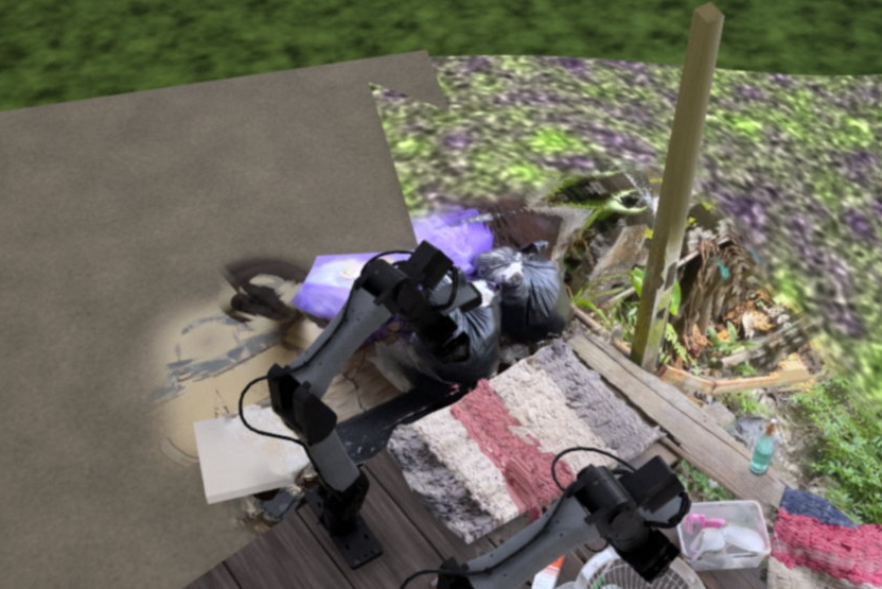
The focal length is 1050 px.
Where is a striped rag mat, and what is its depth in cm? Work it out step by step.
Pixel: (506, 434)
Edges: (414, 496), (610, 389)
Size in pixels = √((610 − 414)² + (496 − 389)²) = 223 px
Real size ≈ 47.7 cm
Distance = focal length × real size ÷ size in pixels = 1050 × 47.7 ÷ 223 = 224.6 cm
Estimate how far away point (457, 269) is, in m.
1.831
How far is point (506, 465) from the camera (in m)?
2.072
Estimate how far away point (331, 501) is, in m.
1.937
